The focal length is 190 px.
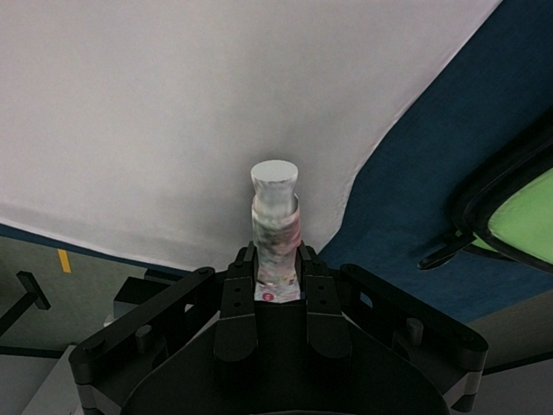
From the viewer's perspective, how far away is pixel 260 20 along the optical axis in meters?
0.09

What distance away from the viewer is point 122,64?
0.10m

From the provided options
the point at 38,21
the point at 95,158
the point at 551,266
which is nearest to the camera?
the point at 38,21

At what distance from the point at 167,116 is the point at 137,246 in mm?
131

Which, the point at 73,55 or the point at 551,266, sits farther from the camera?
the point at 551,266

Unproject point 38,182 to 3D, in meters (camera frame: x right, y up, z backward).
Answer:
(-0.169, 0.018, -0.137)

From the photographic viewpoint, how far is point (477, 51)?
0.328 feet

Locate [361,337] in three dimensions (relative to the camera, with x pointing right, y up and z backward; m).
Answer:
(0.028, -0.044, -0.065)

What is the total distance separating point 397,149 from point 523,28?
0.237ft

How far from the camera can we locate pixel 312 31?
0.09 meters

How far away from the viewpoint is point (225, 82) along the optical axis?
10.4cm

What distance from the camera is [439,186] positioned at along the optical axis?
151 millimetres

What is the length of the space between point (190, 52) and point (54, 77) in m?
0.07

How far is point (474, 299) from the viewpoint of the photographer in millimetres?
267

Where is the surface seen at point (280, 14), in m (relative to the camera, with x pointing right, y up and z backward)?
(0.002, 0.088, -0.088)

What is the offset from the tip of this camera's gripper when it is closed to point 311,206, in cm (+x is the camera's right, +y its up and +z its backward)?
(2.8, 3.8, -0.6)

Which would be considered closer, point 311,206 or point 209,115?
point 209,115

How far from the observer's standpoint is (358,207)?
0.16 m

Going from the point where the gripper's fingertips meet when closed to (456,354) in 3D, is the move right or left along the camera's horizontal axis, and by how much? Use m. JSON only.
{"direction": "right", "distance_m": 0.057}

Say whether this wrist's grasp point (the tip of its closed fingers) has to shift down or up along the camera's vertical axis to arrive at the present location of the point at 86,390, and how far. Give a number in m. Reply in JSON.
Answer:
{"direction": "down", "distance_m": 0.018}

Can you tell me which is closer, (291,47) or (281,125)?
(291,47)

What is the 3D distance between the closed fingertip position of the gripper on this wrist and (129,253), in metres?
0.15

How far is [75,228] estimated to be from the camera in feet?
0.54

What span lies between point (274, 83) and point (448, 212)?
0.18 m

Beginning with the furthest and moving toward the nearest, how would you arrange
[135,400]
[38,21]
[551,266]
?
[551,266], [38,21], [135,400]

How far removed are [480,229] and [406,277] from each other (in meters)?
0.10

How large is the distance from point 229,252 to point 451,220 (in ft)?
0.68
